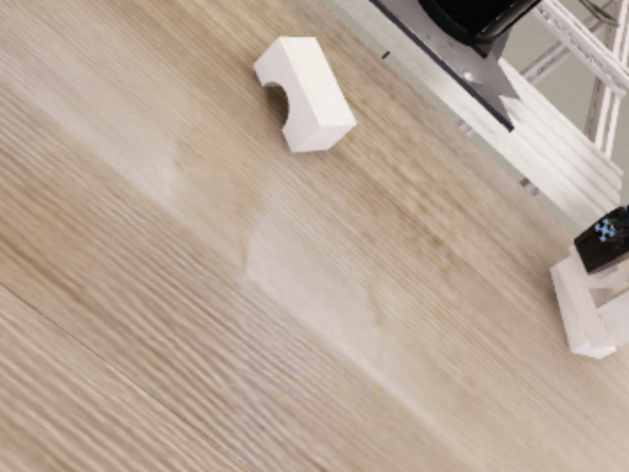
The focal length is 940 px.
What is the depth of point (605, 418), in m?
0.597
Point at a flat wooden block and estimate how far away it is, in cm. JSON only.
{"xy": [594, 297], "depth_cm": 61.0}
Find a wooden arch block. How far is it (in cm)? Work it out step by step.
Pixel: (315, 105)
Opposite edges: (277, 37), (329, 148)
Size in pixels = √((329 - 277)² + (148 - 37)²) = 123 px
True size ≈ 7.3 cm
Depth = focal length · true size / size in pixels = 940 · 7.3 / 123 = 55.8 cm
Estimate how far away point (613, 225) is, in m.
0.561
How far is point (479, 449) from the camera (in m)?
0.512
